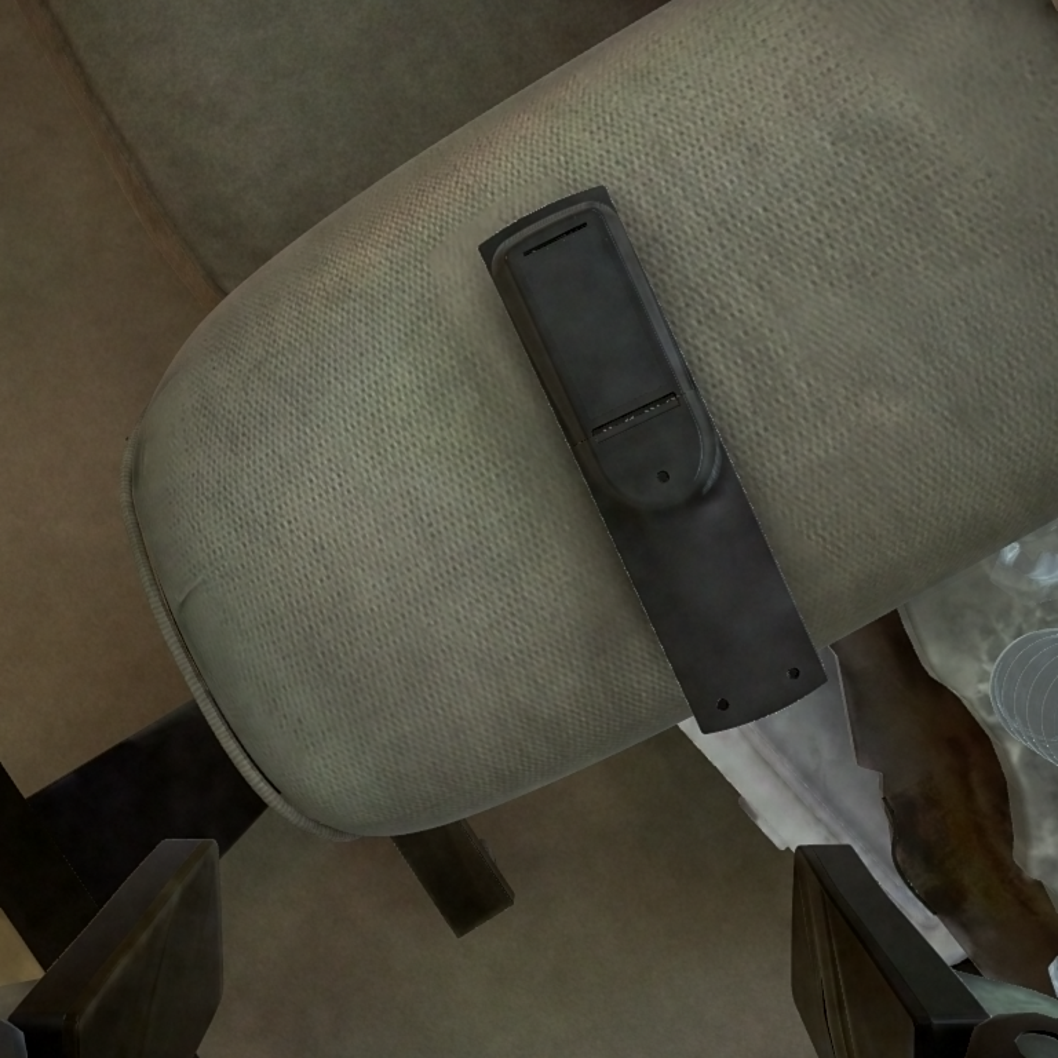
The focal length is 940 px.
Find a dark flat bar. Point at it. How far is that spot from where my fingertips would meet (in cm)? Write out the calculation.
Where the fingertips would meet: pixel (509, 886), depth ≈ 12.7 cm
Dark flat bar: pixel (670, 553), depth ≈ 32.7 cm
Ahead = object depth − fingertip depth = 32.7 − 12.7 = 20.0 cm
Right of the fingertips ≈ 5.2 cm
Down from the fingertips ≈ -4.0 cm
Distance = √(ahead² + right² + down²) = √(20.0² + 5.2² + (-4.0)²) = 21.0 cm
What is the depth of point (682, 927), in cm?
109.3
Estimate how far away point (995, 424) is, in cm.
33.7
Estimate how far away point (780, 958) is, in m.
1.09
